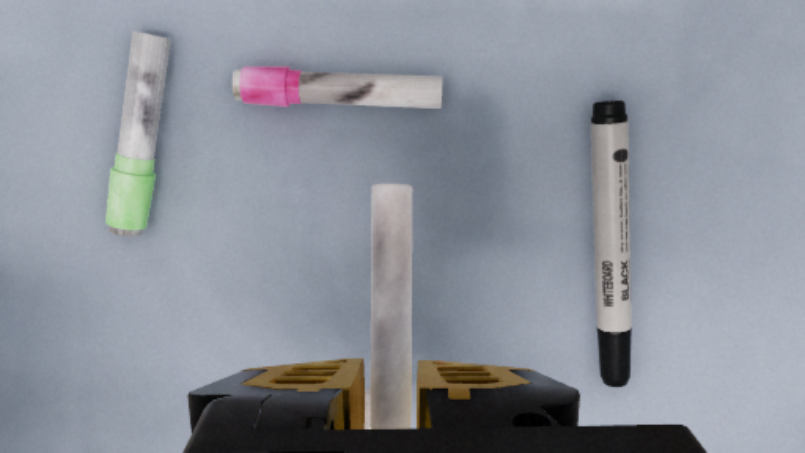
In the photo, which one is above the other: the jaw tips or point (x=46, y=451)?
the jaw tips
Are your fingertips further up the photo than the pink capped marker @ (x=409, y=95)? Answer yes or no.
no
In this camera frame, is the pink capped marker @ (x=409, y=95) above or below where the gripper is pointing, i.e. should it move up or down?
up
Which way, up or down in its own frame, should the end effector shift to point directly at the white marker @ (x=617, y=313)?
down
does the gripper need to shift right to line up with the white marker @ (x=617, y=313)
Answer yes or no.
yes
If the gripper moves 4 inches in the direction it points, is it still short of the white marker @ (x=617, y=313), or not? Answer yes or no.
yes
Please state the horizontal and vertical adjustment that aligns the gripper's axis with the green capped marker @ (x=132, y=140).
4.8 inches to the left; 1.8 inches up
